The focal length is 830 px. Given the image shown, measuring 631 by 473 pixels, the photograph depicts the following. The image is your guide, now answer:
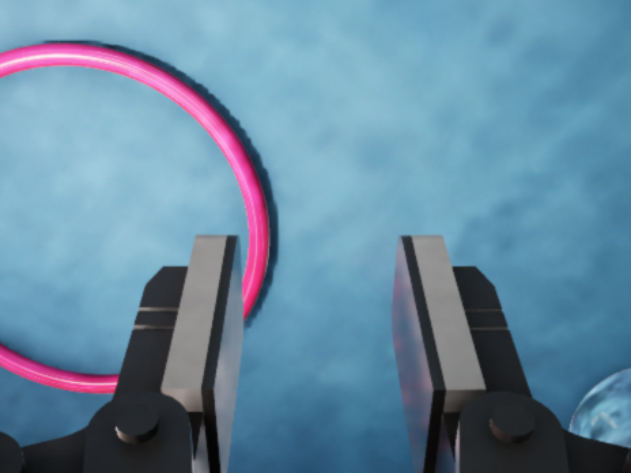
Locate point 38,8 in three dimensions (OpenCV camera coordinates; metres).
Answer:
(-0.079, -0.065, 0.238)

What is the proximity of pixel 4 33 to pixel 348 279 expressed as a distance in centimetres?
12.8

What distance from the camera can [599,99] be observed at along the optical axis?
0.244 meters

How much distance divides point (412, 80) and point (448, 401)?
6.04 inches

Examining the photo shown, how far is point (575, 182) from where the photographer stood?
255 millimetres

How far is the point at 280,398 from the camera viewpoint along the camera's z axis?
0.951ft

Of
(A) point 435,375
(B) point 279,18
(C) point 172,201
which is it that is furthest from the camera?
(C) point 172,201

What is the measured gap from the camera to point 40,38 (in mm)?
241

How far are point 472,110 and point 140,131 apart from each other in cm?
9.9

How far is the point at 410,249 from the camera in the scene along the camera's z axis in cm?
12.9

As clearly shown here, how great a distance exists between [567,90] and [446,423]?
0.163 meters

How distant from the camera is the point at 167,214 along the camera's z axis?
26.2cm

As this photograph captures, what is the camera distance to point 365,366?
0.930 feet

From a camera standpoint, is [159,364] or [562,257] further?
[562,257]

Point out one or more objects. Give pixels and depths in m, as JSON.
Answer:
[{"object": "pink ring", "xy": [201, 112], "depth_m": 0.242}]

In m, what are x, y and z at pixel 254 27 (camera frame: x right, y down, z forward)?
(-0.017, -0.060, 0.238)

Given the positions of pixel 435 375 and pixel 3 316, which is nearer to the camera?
pixel 435 375

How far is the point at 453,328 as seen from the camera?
114 millimetres
